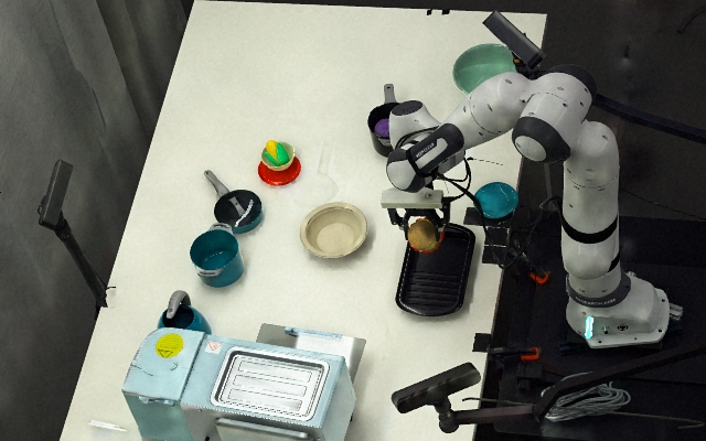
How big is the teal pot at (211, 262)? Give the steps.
True size ≈ 13.5 cm
Edge pixels: (206, 231), (229, 285)
Size in the image = sqrt((229 - 206)^2 + (285 - 231)^2) = 59 px
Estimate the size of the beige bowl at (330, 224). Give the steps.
True size ≈ 15.7 cm
Edge pixels: (300, 229), (367, 229)
Size in the image = 367 - 300 = 67 px
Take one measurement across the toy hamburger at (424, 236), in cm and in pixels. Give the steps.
True size ≈ 8.2 cm
Edge pixels: (410, 225), (437, 247)
Size in the image = sqrt((437 - 410)^2 + (247 - 225)^2) = 35 px
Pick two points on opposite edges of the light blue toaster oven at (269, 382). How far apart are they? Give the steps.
True size ≈ 48.7 cm
Edge pixels: (123, 382), (354, 382)
Size in the image = 354 - 123 = 231 px
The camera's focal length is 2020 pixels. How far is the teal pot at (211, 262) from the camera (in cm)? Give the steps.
Distance = focal length * true size / size in the image = 2020 * 13.5 / 59 = 462.2 cm
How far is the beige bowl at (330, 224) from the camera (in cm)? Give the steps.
Distance = focal length * true size / size in the image = 2020 * 15.7 / 67 = 473.3 cm
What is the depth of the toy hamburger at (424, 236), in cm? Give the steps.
Distance = focal length * true size / size in the image = 2020 * 8.2 / 35 = 473.3 cm
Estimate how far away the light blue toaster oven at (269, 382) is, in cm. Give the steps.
Distance = focal length * true size / size in the image = 2020 * 48.7 / 231 = 425.9 cm
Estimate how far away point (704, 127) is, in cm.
569.2
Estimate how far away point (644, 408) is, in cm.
433.5
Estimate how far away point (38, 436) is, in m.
4.878
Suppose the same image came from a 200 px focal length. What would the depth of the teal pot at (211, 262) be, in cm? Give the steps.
Distance = focal length * true size / size in the image = 200 * 13.5 / 59 = 45.8 cm
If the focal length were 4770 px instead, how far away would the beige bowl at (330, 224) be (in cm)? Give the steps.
Distance = focal length * true size / size in the image = 4770 * 15.7 / 67 = 1117.7 cm
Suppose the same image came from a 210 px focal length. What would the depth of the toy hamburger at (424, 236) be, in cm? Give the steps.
Distance = focal length * true size / size in the image = 210 * 8.2 / 35 = 49.2 cm
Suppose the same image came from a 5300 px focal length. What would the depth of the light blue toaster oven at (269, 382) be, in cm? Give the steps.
Distance = focal length * true size / size in the image = 5300 * 48.7 / 231 = 1117.4 cm
